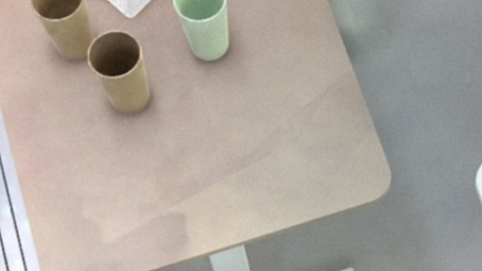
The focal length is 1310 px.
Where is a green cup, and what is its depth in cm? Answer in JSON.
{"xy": [200, 7], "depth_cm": 225.1}
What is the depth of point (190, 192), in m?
2.19
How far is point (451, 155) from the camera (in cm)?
319.8
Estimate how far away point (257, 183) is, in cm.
219.4
